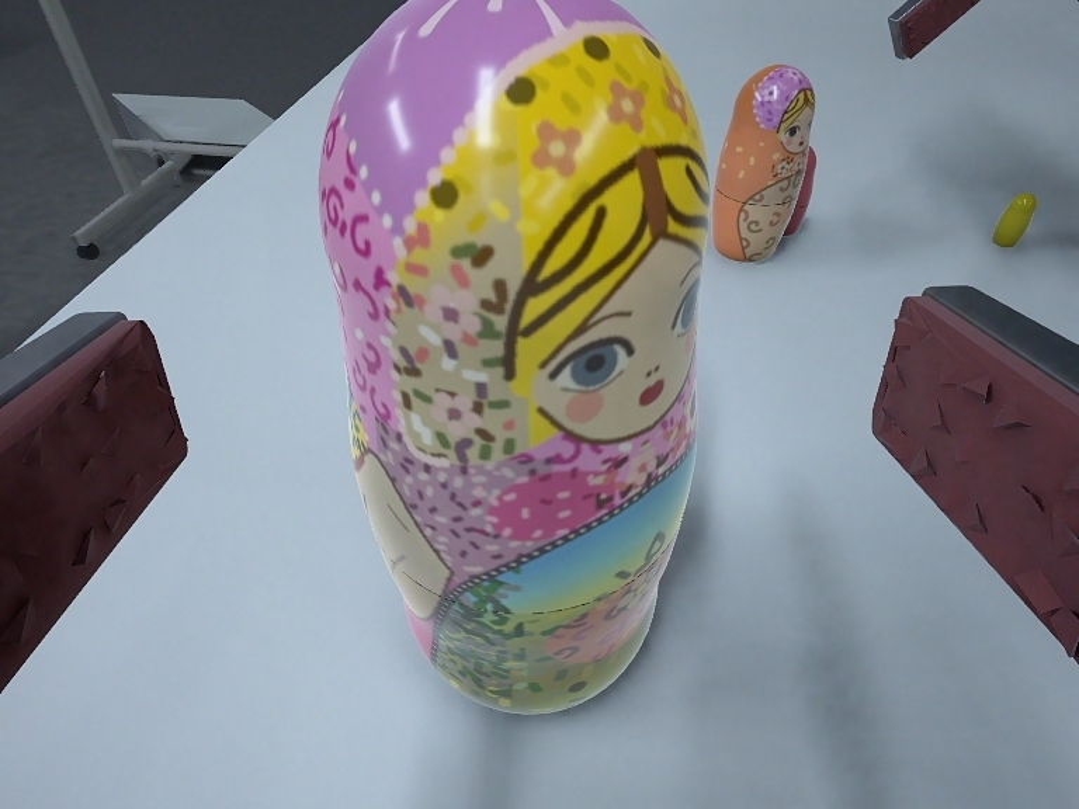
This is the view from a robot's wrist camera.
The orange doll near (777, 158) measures 37 millimeters across.
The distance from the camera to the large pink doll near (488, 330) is 95 millimeters.
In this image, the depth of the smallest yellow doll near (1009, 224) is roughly 353 millimeters.
